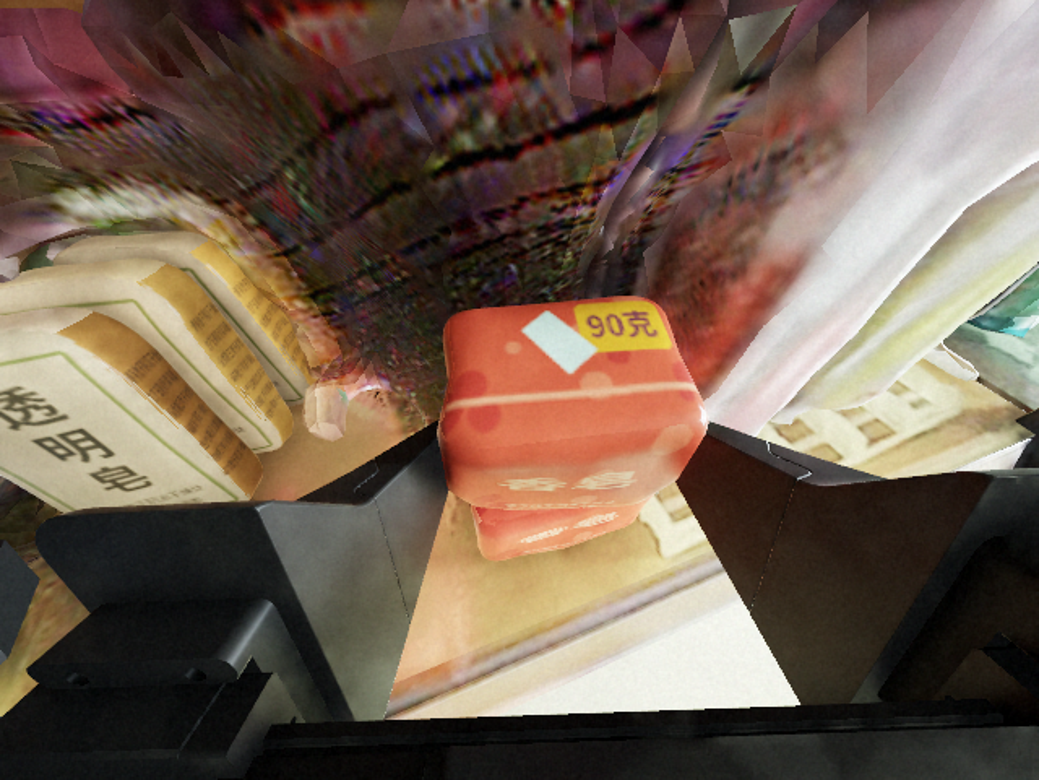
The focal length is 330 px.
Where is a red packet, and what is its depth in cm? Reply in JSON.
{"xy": [546, 368], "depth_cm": 8.1}
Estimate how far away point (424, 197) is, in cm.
10.1
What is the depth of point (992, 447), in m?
0.208
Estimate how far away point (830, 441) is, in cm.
21.3
